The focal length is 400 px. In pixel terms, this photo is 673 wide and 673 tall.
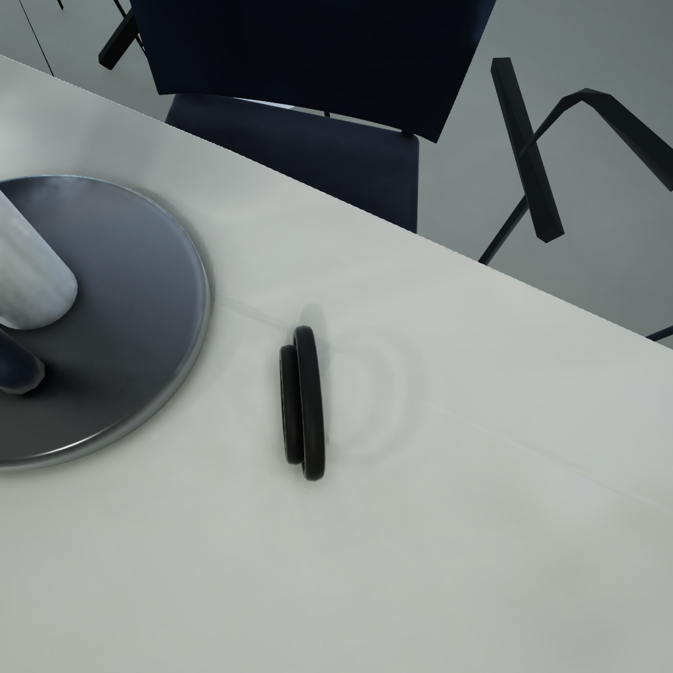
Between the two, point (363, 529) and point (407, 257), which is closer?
point (363, 529)

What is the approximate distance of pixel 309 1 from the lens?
500mm

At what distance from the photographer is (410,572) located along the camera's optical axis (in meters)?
0.21

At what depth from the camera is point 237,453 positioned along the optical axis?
0.705 feet

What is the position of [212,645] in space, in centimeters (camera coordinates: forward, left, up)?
(18.3, 5.6, -14.1)

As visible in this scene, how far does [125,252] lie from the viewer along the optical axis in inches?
8.99

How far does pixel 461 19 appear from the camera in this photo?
0.50 metres

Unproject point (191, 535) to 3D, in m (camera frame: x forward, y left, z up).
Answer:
(0.198, 0.071, -0.098)

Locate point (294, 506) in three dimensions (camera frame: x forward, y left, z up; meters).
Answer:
(0.209, 0.022, -0.089)

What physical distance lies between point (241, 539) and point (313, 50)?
23.62 inches

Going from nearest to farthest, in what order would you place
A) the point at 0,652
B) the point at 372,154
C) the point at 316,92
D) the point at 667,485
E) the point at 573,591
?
the point at 0,652 < the point at 573,591 < the point at 667,485 < the point at 316,92 < the point at 372,154

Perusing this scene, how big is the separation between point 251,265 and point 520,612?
0.25 metres

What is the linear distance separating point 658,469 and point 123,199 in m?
0.37

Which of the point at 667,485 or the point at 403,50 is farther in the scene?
the point at 403,50

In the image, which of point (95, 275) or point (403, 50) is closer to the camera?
point (95, 275)

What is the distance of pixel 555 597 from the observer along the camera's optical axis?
0.21 m

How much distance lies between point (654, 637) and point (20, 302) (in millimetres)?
358

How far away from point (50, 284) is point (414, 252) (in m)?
0.21

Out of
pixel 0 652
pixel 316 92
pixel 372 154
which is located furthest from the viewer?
pixel 372 154

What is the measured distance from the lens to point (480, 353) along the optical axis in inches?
10.22

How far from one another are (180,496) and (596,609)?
22.6 cm

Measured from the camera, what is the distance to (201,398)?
223mm

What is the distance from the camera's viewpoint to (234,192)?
0.28 meters
